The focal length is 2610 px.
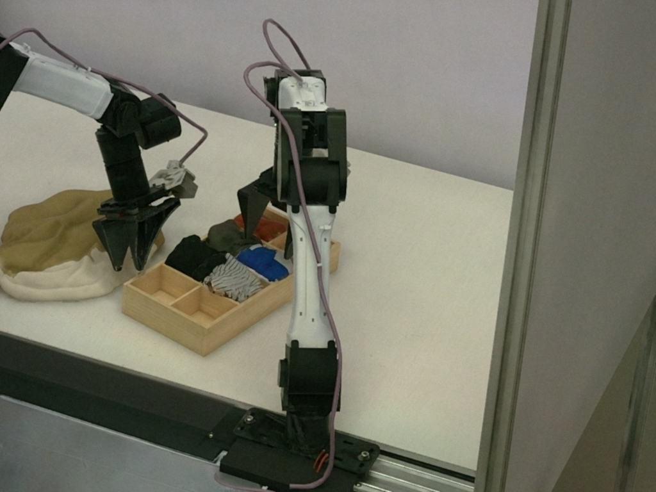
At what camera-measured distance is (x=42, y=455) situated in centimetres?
357.8

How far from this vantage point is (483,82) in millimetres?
4175

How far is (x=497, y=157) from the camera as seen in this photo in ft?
13.900

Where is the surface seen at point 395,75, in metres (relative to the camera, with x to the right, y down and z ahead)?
(0.109, -0.275, 4.231)

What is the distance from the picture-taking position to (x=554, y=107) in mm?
2865

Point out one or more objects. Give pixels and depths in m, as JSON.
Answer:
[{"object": "black rolled underwear", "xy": [207, 259], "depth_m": 3.865}, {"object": "grey striped rolled underwear", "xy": [237, 281], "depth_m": 3.833}, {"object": "wooden compartment box", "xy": [155, 292], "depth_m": 3.901}]

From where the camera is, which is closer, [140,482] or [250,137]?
[140,482]

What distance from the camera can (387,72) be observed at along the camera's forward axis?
4233 millimetres

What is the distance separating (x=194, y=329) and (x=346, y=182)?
0.383 metres

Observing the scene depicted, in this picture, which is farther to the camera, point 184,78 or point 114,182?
point 184,78

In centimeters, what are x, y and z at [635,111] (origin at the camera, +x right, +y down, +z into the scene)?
(41.3, -18.1, 351.1)

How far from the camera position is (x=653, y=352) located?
427.1 cm

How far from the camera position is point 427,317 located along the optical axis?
390.8 centimetres

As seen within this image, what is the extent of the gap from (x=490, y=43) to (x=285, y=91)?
0.548 meters

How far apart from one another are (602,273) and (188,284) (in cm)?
63.6

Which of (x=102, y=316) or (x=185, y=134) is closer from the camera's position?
(x=102, y=316)

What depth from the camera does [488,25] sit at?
411.7 cm

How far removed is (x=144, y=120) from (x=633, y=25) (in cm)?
81.4
